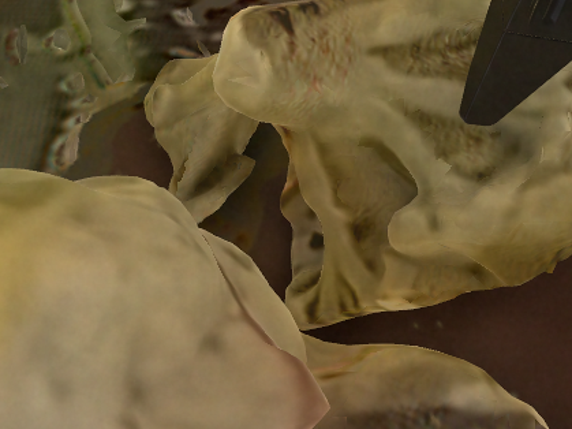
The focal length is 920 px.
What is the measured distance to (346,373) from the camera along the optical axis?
1.034 feet

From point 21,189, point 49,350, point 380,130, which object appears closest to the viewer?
point 49,350

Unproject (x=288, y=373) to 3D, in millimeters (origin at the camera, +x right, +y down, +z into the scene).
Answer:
(1, 42, 243)

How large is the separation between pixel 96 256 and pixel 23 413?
3.8 cm

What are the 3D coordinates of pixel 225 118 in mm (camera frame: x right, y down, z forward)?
(-24, -38, 367)

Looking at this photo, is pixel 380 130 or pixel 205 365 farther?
pixel 380 130

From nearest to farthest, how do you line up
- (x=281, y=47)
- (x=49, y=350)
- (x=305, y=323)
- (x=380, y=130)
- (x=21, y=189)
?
(x=49, y=350) < (x=21, y=189) < (x=281, y=47) < (x=380, y=130) < (x=305, y=323)

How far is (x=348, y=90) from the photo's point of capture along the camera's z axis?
31.4cm

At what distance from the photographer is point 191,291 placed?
233 millimetres

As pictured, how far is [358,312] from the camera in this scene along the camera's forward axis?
341 mm

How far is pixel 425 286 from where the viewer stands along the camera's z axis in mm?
322

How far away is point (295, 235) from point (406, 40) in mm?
97

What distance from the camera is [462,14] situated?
1.032 ft

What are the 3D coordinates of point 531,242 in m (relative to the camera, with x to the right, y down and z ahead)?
(0.081, 0.009, 0.307)

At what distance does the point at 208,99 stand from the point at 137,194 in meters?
0.12

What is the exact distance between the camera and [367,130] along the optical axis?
12.59 inches

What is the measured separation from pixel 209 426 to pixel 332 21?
14.4cm

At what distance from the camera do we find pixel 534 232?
303mm

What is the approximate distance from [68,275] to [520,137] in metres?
0.18

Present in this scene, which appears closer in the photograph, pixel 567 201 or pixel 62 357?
pixel 62 357

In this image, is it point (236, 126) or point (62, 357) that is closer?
point (62, 357)

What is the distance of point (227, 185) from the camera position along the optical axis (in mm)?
373

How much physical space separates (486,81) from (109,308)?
0.392 feet
